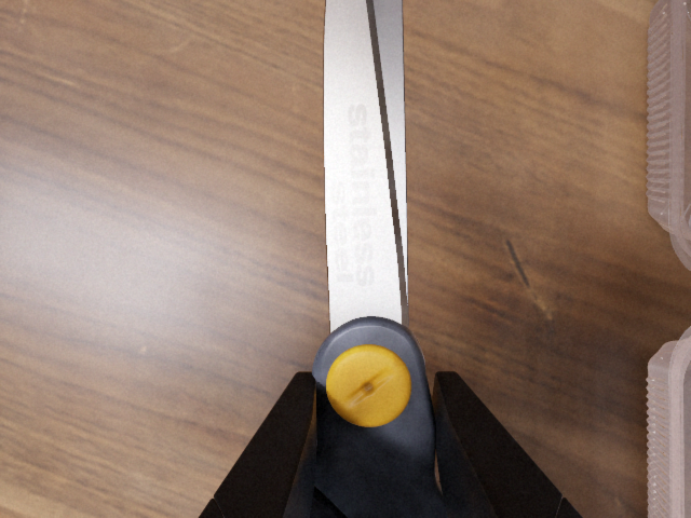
From where the picture was taken, the spot at (395, 418) is about 102 millimeters away.
The spot at (571, 31) lies at a distance from the spot at (614, 330) of about 125 millimeters.
The spot at (138, 165) and the spot at (395, 418) are 156 millimeters apart.
The estimated distance from the spot at (633, 186) to the spot at (579, 453) is 115 millimeters.
The spot at (212, 120) is at a depth of 210 millimeters.
